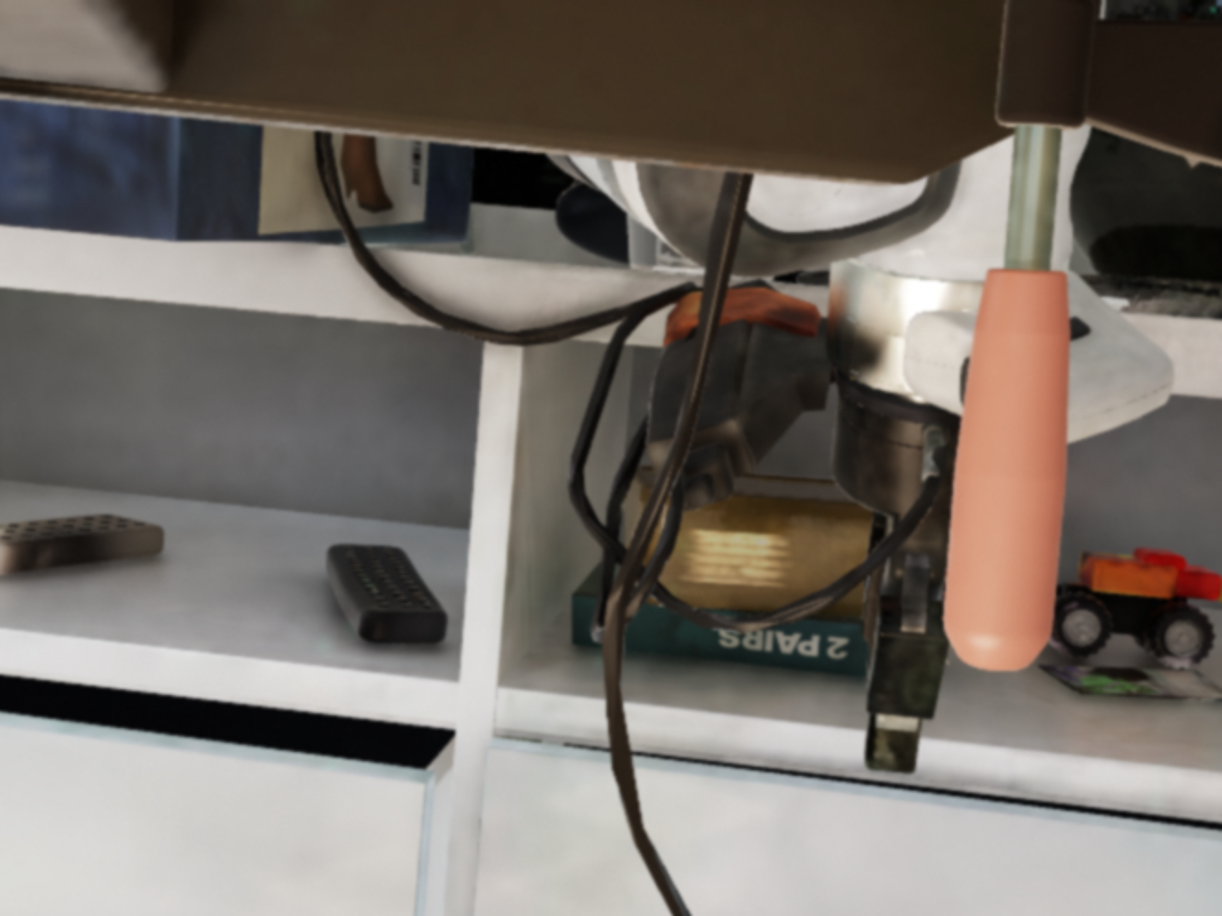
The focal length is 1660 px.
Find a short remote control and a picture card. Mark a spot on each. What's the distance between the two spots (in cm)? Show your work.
Short remote control: at (61, 539), depth: about 98.5 cm
Picture card: at (1182, 681), depth: about 93.4 cm
Gap in the image plane: about 65.4 cm
Depth gap = 98.5 - 93.4 = 5.1 cm
Total distance = sqrt(gap in the image plane^2 + depth gap^2) = sqrt(65.4^2 + 5.1^2) = 65.6 cm
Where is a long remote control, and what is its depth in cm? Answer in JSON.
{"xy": [380, 616], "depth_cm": 86.1}
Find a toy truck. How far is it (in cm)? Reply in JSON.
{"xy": [1123, 594], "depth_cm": 98.1}
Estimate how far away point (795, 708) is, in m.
0.81
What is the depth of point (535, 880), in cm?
78.8
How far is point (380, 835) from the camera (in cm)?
78.2
